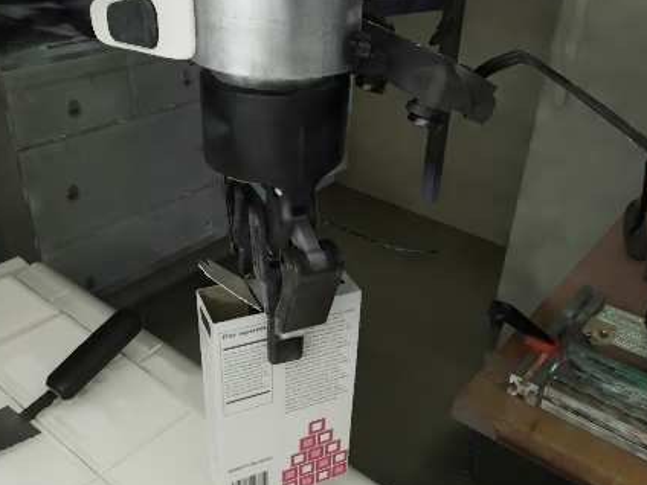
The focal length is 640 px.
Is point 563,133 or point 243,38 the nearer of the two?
point 243,38

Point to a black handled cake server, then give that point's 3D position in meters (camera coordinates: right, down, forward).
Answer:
(99, 345), at (-0.211, 0.098, 0.616)

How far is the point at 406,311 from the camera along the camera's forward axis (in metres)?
2.303

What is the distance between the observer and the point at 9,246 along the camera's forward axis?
2.088m

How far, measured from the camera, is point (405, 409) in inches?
74.34

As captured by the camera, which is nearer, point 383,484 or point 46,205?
point 383,484

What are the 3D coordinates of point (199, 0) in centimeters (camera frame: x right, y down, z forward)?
(-5.4, -10.5, 28.4)

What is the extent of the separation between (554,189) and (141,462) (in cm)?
141.6

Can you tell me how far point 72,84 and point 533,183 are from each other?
1311 millimetres

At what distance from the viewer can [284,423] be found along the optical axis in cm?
43.0

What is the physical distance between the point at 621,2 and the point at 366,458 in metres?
1.285

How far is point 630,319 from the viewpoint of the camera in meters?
0.926

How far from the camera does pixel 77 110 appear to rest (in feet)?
6.183

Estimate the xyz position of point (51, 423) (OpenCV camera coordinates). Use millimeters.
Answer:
(-244, 162, 585)

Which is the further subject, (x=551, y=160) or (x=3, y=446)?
(x=551, y=160)

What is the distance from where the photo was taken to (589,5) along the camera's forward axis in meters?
1.454

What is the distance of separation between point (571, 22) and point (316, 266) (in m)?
1.394

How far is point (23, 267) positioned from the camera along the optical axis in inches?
31.50
